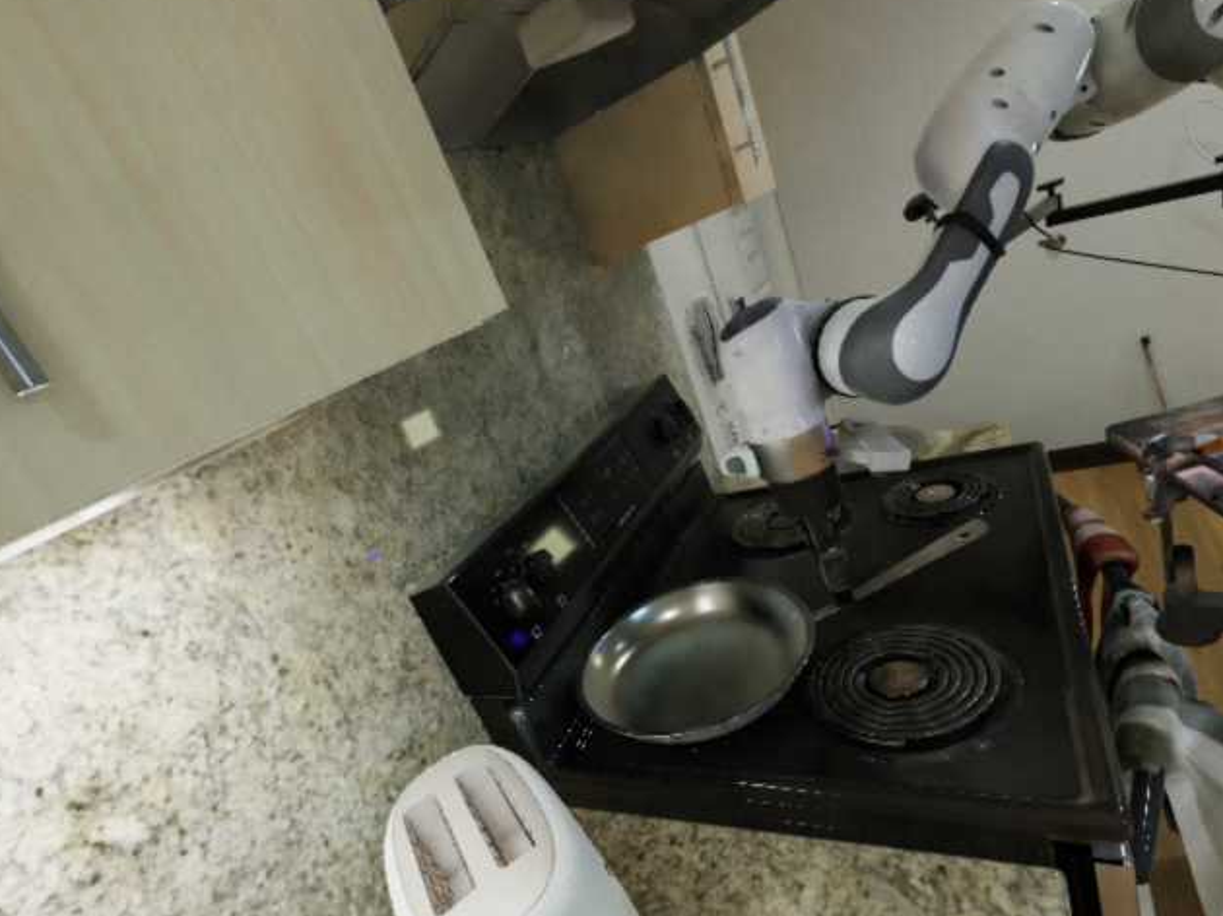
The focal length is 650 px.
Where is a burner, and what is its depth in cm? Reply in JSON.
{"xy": [859, 651], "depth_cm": 79.5}
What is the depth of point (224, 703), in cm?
59.3
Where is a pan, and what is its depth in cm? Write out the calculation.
Pixel: (668, 682)
Endpoints: (578, 701), (814, 622)
Span in the image = √((814 - 578)² + (701 - 622)²) = 249 px
Actual span ≈ 30.8 cm
Distance = focal length · actual span / span in the image = 650 · 30.8 / 249 = 80.4 cm
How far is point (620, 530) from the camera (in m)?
1.018
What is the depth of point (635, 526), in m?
1.068
